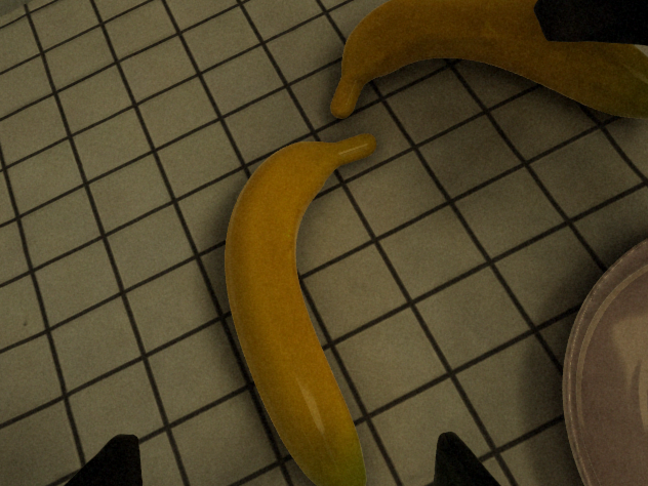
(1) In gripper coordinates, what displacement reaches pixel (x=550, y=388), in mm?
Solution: The TCP reaches pixel (x=550, y=388) after a tool-frame translation of 124 millimeters right, 26 millimeters down and 72 millimeters forward.
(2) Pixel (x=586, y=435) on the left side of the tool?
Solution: no
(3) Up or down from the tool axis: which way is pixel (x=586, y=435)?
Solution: To aim directly at pixel (x=586, y=435), the end effector must shift, in its own frame, down.
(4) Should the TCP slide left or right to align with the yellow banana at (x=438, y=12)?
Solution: The side of the gripper that the yellow banana at (x=438, y=12) is on is the right.
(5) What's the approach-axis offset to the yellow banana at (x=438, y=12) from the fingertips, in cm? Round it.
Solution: Measured along the approach axis, the fingertips are short of the yellow banana at (x=438, y=12) by 16 centimeters.
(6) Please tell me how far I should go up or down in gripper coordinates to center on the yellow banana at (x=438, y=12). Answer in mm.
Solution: The TCP, moving up or down in the end effector's frame to center on the yellow banana at (x=438, y=12), needs to go 153 millimeters up.
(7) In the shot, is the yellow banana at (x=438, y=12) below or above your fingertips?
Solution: In the shot, the yellow banana at (x=438, y=12) is above the fingertips.
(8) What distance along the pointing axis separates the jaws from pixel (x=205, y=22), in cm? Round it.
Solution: Ignoring sideways offset, pixel (x=205, y=22) is ahead of the fingertips along the gripper's axis by 23 centimeters.
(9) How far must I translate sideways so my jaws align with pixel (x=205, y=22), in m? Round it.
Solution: The lateral move that lines the hand up with pixel (x=205, y=22) is 0.06 meters left.
